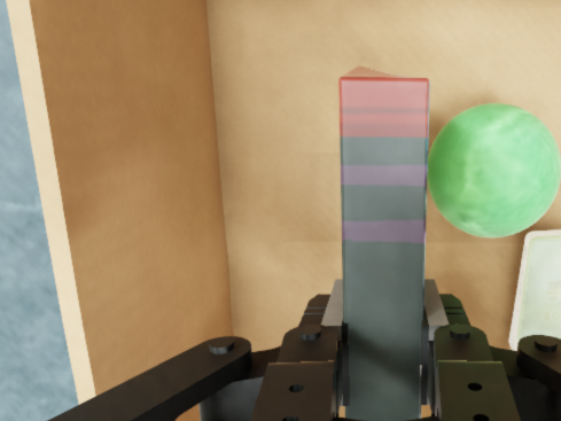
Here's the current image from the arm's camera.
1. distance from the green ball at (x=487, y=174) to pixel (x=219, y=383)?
Around 142 millimeters.
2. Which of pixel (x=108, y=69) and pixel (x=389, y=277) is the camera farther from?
Pixel (x=108, y=69).
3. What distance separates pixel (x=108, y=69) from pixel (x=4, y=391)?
Around 255 millimeters.
